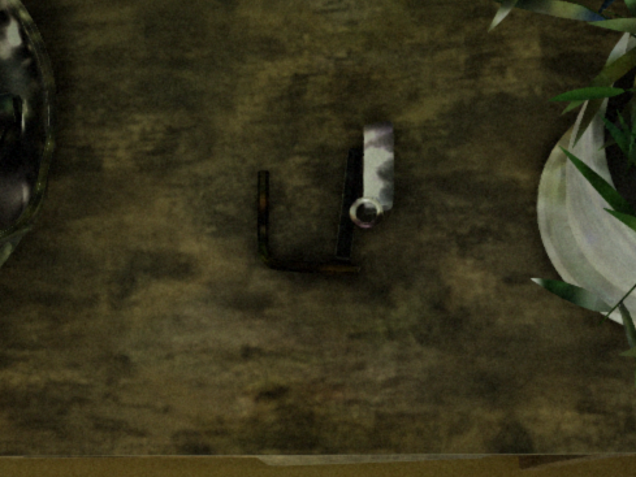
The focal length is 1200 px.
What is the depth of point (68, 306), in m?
0.76
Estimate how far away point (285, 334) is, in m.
0.75
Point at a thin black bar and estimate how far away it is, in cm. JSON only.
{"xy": [347, 241], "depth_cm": 75.2}
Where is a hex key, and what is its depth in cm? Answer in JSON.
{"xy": [263, 211], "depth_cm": 76.8}
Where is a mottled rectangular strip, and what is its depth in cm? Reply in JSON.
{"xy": [380, 173], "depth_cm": 75.6}
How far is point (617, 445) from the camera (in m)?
0.72
